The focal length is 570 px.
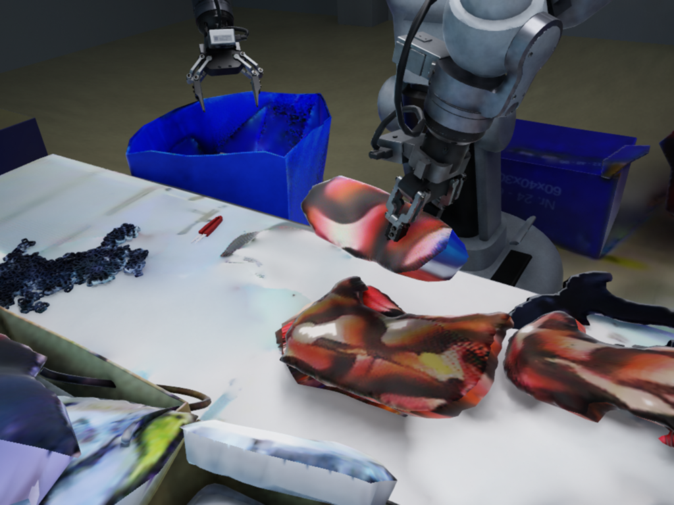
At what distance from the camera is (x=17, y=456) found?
426 mm

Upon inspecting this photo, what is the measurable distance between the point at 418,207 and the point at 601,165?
54.40 inches

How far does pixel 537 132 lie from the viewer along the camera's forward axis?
2087 mm

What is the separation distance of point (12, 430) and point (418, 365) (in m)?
0.433

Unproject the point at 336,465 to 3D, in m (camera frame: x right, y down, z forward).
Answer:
(-0.001, 0.165, 0.443)

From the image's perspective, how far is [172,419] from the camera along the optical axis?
19.97 inches

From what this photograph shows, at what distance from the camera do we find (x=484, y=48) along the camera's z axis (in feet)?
1.671

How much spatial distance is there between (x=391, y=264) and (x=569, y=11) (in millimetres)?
316

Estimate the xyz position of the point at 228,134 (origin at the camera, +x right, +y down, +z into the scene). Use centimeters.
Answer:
(-35.0, -38.2, 184.2)

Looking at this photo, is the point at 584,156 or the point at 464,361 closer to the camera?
the point at 464,361

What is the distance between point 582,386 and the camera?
0.701 meters

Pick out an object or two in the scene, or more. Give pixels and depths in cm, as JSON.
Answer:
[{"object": "printed bag", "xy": [336, 206], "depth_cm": 76.9}]

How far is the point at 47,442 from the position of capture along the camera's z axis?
17.03 inches

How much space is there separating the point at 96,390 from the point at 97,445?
0.180 meters

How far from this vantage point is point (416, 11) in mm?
1026

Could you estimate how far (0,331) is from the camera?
2.252 feet

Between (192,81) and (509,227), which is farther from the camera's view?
(509,227)

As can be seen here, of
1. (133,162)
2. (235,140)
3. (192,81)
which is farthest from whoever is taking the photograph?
(235,140)
